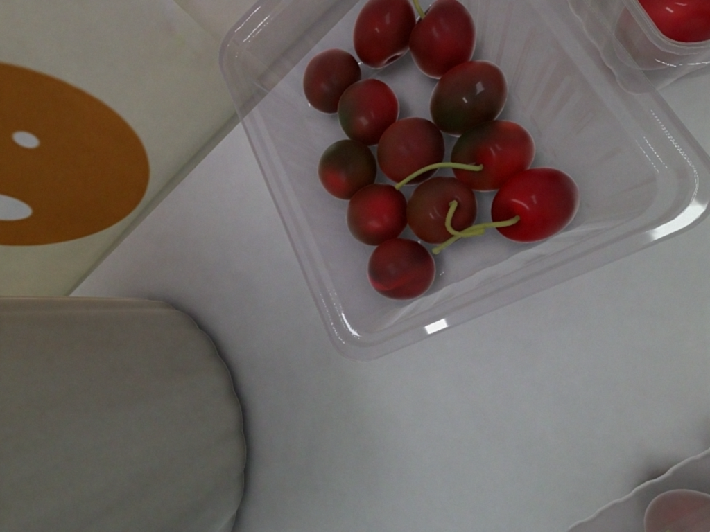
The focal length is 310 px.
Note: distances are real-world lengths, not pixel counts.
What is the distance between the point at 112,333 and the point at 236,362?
7.0cm

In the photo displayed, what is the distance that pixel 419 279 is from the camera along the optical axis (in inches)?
5.25

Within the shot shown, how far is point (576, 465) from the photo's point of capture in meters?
0.131

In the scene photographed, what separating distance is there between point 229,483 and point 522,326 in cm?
18.5

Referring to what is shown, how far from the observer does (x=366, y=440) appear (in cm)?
16.7

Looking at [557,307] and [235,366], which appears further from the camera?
[235,366]

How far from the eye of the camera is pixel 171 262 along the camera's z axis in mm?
234

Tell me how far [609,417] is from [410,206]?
0.120 metres

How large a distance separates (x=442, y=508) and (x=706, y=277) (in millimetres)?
150

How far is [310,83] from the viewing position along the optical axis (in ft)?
0.514

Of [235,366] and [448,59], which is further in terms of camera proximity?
[235,366]

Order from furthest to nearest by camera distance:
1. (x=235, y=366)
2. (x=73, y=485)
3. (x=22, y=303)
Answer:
1. (x=235, y=366)
2. (x=22, y=303)
3. (x=73, y=485)

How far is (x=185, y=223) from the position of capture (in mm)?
230

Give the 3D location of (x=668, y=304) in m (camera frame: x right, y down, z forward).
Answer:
(0.123, 0.015, 0.121)

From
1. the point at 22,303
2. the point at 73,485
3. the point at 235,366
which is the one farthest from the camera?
the point at 235,366

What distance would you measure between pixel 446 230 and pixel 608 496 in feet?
0.416

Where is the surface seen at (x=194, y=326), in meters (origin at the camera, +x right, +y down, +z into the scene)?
(-0.111, 0.042, 0.214)

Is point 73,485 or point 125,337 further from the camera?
point 125,337

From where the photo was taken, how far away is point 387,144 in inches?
5.42

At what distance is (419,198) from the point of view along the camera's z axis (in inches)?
5.17

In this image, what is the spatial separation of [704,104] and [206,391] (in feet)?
0.879

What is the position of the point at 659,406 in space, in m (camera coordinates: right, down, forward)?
(0.119, 0.055, 0.121)

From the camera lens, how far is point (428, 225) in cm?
13.0
